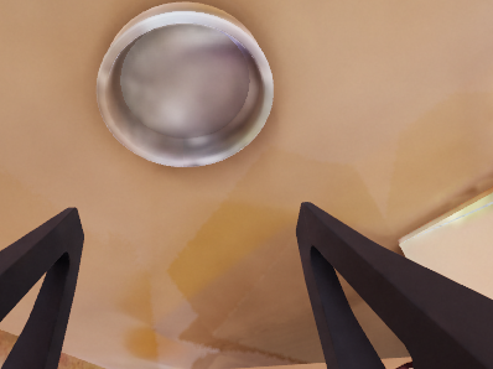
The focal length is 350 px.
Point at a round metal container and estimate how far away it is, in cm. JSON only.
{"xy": [213, 81], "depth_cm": 17.2}
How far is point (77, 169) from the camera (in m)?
0.213
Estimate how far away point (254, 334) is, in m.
0.381
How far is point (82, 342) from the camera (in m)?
0.378
